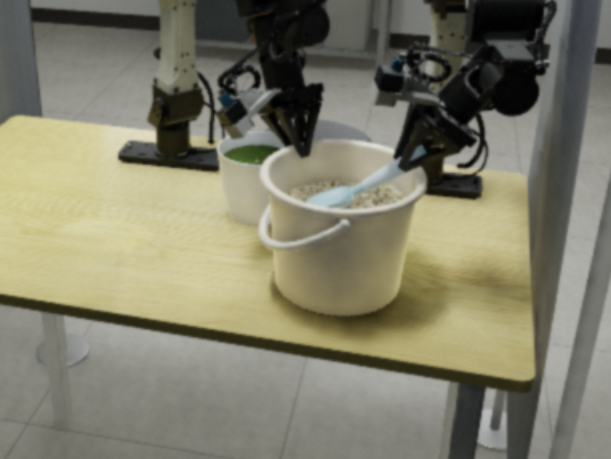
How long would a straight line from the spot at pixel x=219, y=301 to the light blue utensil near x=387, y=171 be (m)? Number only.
0.30
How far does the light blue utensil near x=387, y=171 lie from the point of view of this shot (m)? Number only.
1.20
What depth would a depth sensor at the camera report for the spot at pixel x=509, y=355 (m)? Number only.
1.17
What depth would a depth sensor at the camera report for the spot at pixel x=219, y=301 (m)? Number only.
1.25
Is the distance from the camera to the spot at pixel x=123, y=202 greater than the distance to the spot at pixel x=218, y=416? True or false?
false
